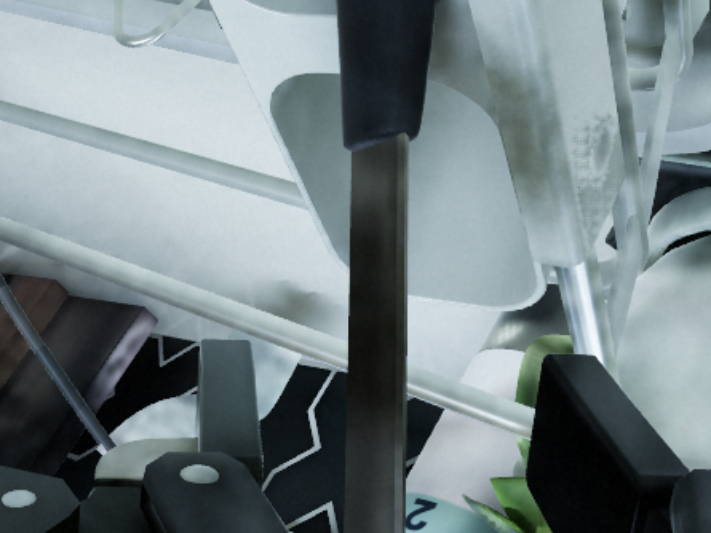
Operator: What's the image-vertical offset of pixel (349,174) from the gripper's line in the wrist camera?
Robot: Up: 0.4 inches.
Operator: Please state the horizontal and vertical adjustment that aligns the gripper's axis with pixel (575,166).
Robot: Right: 1.4 inches and up: 1.0 inches.
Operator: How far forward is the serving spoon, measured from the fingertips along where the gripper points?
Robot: 0.6 inches.
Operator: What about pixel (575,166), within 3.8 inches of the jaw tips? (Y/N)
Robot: Y.
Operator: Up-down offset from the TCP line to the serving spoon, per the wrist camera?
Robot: Up: 2.2 inches.
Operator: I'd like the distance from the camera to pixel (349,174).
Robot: 9.8 inches.
